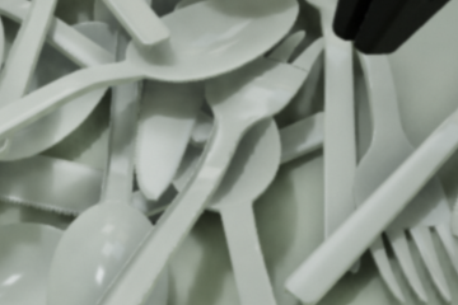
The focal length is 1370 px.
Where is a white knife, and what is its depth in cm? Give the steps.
Location: (158, 120)
Endpoints: (137, 129), (188, 143)
Apparent size = sqrt((188 - 137)^2 + (143 - 129)^2) = 53 px
Physical size ≈ 1.4 cm
Distance = focal length * physical size / apparent size = 1370 * 1.4 / 53 = 36.2 cm
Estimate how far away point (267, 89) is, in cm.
36.7
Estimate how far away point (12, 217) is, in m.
0.375
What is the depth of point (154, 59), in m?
0.375
